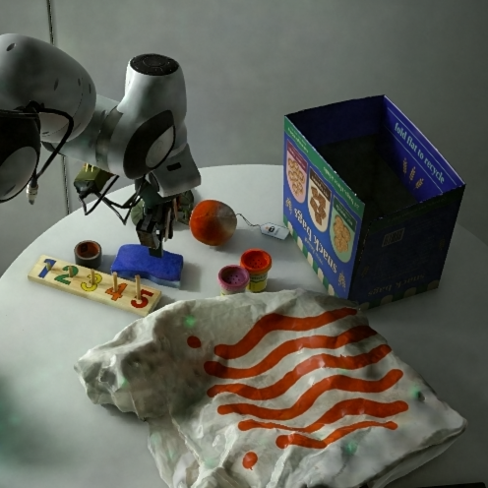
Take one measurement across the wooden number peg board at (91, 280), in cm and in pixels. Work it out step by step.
True size ≈ 22.1 cm
Endpoints: (35, 263), (158, 301)
Apparent size = √((158 − 35)² + (301 − 263)²) = 129 px
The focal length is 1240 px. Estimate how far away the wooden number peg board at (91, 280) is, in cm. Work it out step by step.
Depth = focal length × true size ÷ apparent size = 1240 × 22.1 ÷ 129 = 212.4 cm
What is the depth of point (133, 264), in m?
2.04
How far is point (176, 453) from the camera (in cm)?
179.3
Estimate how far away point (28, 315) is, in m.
1.99
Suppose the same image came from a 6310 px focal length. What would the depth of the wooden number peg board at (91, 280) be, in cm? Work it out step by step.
Depth = focal length × true size ÷ apparent size = 6310 × 22.1 ÷ 129 = 1081.0 cm
